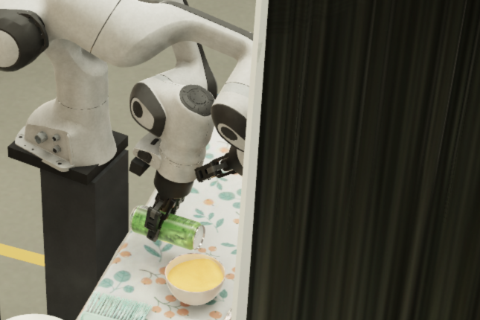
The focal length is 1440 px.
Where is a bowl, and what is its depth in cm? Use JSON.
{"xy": [208, 280], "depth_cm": 275.9}
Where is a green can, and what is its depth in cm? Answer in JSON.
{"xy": [177, 234], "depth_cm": 279.4}
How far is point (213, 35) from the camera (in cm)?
234.0
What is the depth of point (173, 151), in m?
2.662
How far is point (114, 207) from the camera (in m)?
3.199
